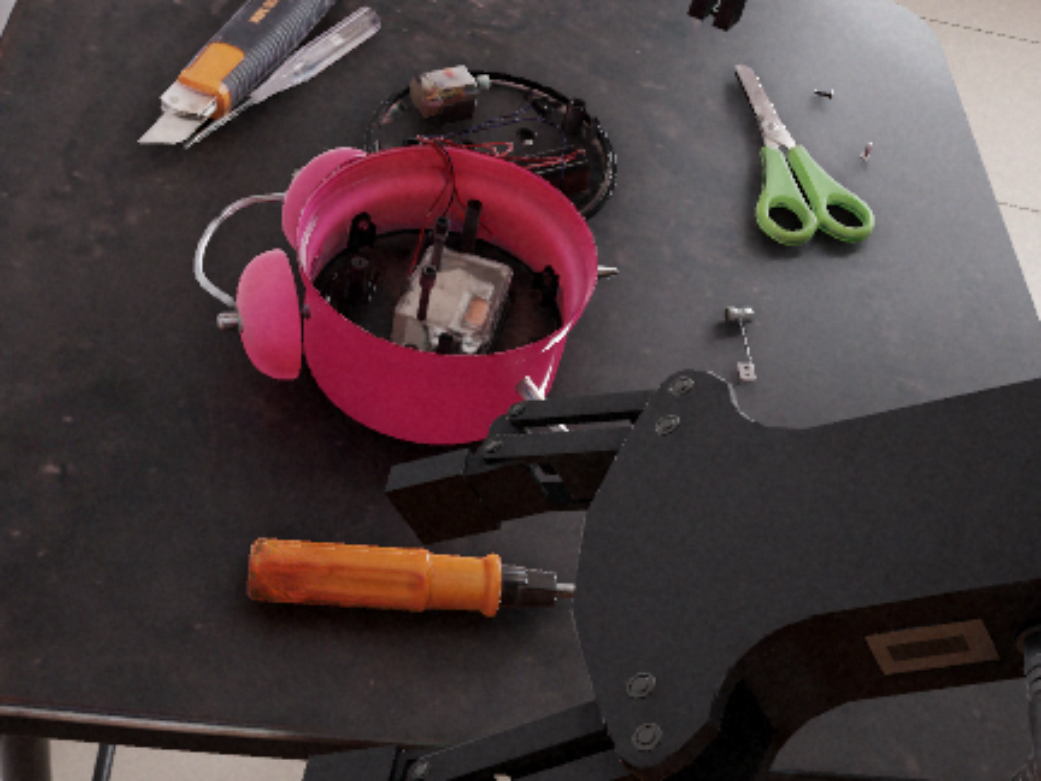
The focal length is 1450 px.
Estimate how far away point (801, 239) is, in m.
0.659
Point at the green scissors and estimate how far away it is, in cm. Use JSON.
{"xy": [827, 189], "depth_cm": 68.3}
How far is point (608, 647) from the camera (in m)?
0.246
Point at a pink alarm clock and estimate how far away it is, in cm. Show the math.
Location: (509, 251)
Edge pixels: (334, 402), (464, 147)
Apparent span = sqrt((464 - 334)**2 + (402 - 147)**2) = 286 px
Real span ~ 12.0 cm
Depth = focal length * real span / apparent span = 1450 * 12.0 / 286 = 60.8 cm
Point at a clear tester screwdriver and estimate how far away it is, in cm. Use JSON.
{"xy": [304, 59], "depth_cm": 69.6}
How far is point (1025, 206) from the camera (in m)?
1.867
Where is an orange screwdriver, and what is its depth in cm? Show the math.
Location: (406, 591)
Edge pixels: (408, 609), (412, 549)
Apparent span = sqrt((412 - 408)**2 + (609 - 549)**2) = 60 px
Real span ~ 2.0 cm
Depth = focal length * real span / apparent span = 1450 * 2.0 / 60 = 48.3 cm
